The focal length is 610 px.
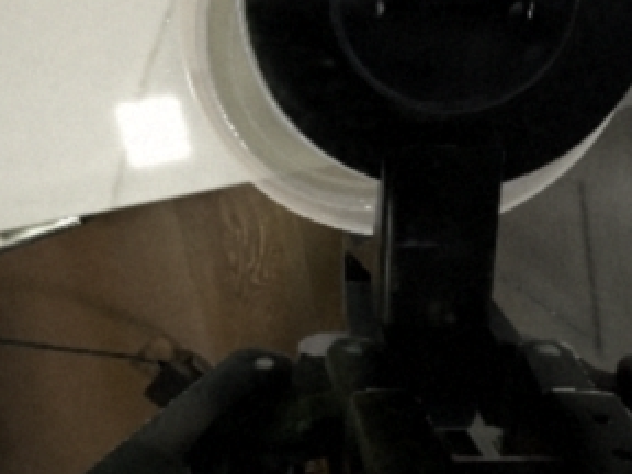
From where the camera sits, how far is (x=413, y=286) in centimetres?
13.9

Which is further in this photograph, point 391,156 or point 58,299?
point 58,299

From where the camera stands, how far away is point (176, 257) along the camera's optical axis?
46.63 inches

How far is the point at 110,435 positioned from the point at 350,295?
4.058ft

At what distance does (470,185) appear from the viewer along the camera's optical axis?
0.446 ft

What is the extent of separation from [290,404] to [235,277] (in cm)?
109.5

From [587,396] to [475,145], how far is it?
6.1cm

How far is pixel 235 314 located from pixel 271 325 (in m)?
0.074

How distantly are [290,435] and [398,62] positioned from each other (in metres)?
0.088

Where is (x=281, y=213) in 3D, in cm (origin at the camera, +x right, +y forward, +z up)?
(-6.7, 118.3, 4.4)

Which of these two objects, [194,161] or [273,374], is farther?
[194,161]

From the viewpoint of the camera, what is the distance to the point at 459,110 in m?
0.138

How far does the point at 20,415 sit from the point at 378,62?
1.310 metres

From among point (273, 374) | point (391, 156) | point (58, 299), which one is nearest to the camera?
point (273, 374)

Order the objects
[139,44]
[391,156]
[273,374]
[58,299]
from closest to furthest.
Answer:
[273,374]
[391,156]
[139,44]
[58,299]

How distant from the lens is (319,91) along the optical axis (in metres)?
0.136

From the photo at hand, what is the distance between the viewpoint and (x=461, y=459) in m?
0.097

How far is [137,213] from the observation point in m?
1.163

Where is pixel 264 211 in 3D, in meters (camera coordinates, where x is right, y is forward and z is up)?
(-0.101, 1.179, 0.048)

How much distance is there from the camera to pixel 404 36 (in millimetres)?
145

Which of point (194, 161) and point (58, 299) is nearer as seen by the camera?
point (194, 161)

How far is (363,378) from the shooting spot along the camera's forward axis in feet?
0.372

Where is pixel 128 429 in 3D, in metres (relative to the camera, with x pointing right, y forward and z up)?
(-0.392, 1.243, -0.401)
